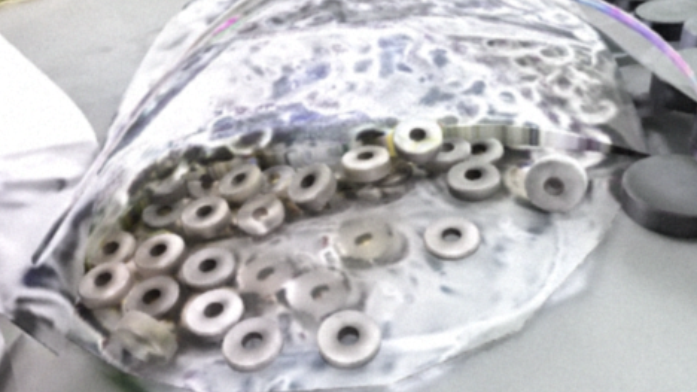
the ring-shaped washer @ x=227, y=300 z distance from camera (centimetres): 18.8
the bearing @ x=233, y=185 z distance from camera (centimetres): 23.1
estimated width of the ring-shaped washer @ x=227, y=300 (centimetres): 1.9
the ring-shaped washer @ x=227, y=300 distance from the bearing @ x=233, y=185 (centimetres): 5.8
